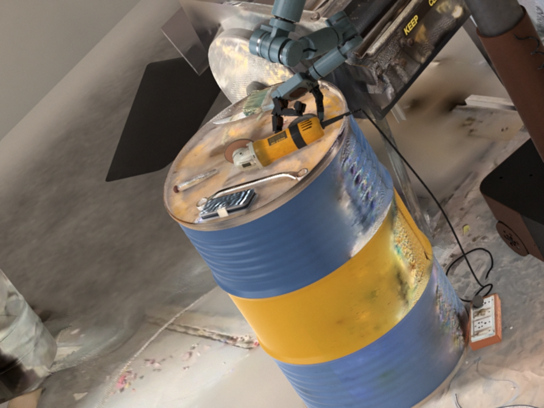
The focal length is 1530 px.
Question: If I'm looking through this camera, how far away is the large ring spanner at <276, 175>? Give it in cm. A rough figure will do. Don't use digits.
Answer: Four hundred twenty-nine centimetres.

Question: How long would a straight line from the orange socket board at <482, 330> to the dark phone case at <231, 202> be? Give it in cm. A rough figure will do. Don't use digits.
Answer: Ninety-nine centimetres.

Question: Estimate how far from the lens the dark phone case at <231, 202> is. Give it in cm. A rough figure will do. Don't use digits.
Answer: Four hundred twenty-nine centimetres.

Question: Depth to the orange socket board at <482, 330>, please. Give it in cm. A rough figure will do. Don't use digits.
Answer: Four hundred seventy-seven centimetres.

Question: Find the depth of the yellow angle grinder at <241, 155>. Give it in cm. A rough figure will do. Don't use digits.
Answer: Four hundred thirty-nine centimetres.

